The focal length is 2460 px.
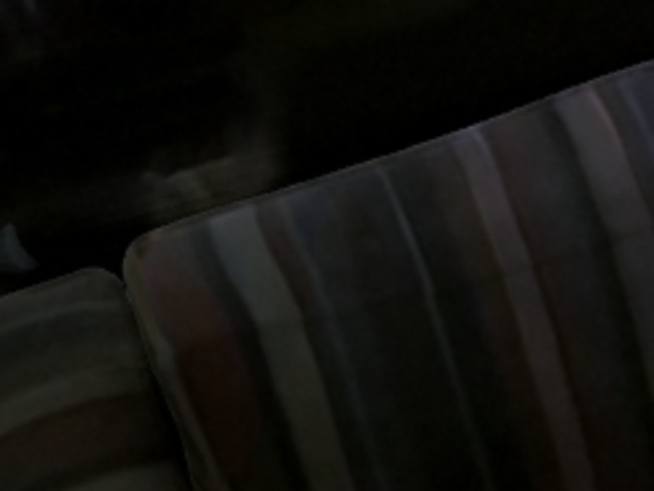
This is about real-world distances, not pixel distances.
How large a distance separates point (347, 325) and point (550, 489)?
0.181 meters

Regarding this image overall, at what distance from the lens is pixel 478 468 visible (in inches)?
55.86

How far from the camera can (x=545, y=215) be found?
1.364m

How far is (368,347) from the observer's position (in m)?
1.359

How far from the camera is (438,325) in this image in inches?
53.74

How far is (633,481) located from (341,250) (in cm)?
24.6

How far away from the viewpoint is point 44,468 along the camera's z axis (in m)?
1.439

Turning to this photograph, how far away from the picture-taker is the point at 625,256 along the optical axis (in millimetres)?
1377

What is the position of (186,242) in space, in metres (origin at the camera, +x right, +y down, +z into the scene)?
(-0.077, -0.002, 1.369)

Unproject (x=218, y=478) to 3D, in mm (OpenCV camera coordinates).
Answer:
(-61, 131, 1398)

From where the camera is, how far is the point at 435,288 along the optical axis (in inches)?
53.47

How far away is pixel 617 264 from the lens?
1377 mm

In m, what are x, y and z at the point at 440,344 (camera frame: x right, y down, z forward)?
(0.063, 0.055, 1.369)

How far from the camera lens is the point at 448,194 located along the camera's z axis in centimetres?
136.6
